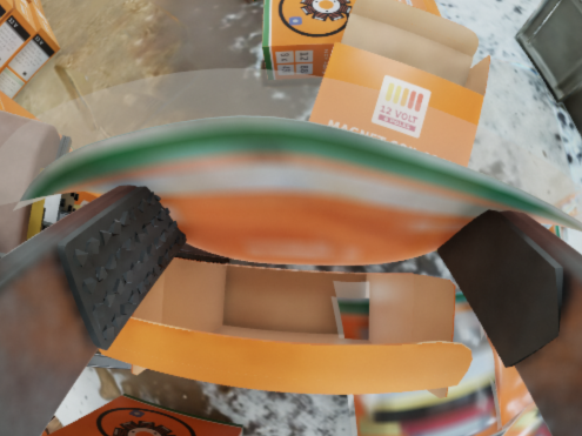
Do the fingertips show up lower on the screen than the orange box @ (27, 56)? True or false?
True.
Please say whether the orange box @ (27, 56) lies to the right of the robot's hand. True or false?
False.
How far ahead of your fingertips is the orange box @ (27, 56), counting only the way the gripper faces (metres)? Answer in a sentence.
In the pointing direction, the distance still to close between the jaws and the orange box @ (27, 56) is 0.194 metres.
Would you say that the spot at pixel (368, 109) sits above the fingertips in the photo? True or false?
True.
